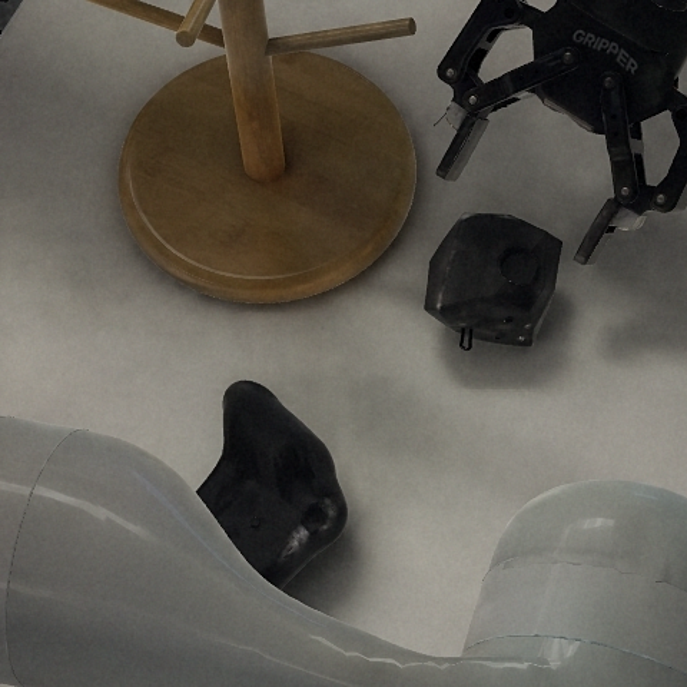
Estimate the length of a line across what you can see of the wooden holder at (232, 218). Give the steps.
Actual size ≈ 16.3 cm
Edge pixels: (122, 151), (414, 151)
Size in the image = 414 − 122 = 292 px
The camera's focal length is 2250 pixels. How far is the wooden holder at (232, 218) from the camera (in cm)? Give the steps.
Depth = focal length × actual size / size in the image = 2250 × 16.3 / 292 = 125.6 cm
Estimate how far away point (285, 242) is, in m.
1.225
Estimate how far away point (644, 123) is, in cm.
127.8
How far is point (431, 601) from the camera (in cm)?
114.2
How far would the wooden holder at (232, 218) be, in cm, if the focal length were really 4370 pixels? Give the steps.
Depth = focal length × actual size / size in the image = 4370 × 16.3 / 292 = 243.9 cm
